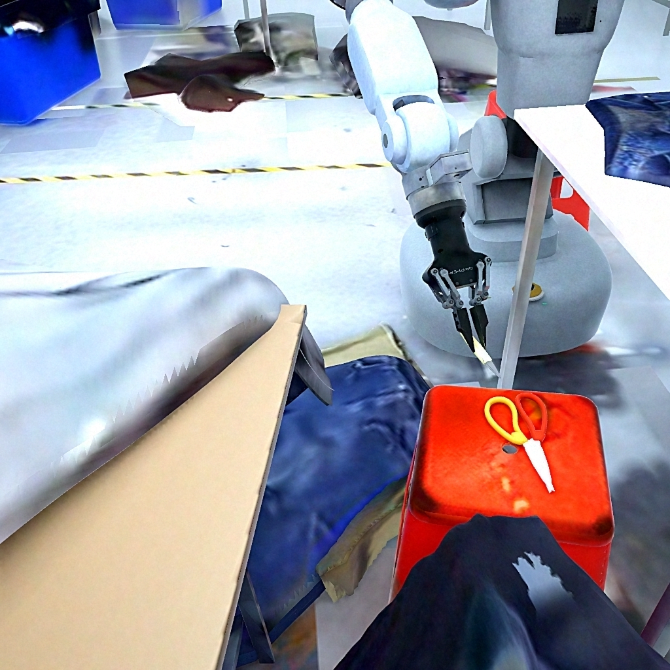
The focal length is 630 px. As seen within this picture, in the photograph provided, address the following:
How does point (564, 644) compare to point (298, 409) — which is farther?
point (298, 409)

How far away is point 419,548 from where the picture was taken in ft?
2.992

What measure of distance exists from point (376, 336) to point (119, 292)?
124.4cm

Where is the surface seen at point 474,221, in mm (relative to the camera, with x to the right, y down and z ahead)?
(373, -304, 1694)

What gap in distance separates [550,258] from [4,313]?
1396 mm

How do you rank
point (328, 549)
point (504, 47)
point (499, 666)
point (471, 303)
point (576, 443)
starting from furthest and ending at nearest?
point (504, 47), point (328, 549), point (576, 443), point (471, 303), point (499, 666)

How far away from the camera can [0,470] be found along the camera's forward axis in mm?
519

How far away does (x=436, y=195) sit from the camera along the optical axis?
2.708 ft

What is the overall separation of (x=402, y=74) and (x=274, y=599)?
2.996ft

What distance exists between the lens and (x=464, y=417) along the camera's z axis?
0.996m

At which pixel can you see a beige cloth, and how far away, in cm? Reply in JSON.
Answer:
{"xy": [366, 526], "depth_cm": 121.6}

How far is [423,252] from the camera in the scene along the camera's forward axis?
1761 millimetres

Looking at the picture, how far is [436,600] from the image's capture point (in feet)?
2.387

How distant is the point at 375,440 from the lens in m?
1.389

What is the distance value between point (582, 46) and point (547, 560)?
3.386ft

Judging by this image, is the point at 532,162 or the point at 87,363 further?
the point at 532,162

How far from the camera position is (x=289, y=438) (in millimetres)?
1360

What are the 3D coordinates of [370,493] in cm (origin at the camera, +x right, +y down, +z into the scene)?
(7.4, 32.7, 130.3)
